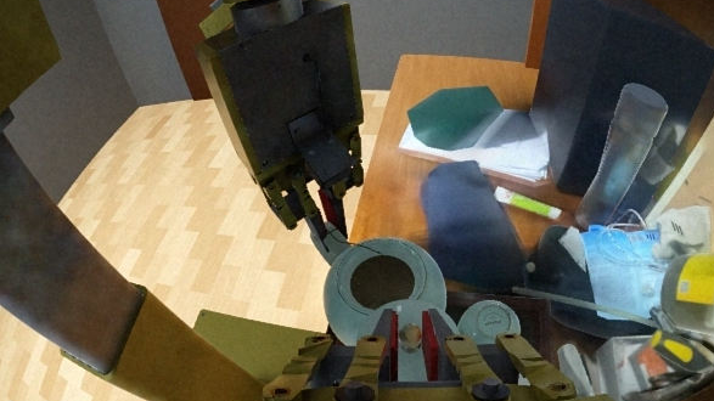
Depth-wise, along the approach, the dark blue pouch at pixel 462,212 lies in front of the fingers by 30.1 centimetres.
The side-to-side move that centers the gripper on the dark blue pouch at pixel 462,212 is 8.2 centimetres right.
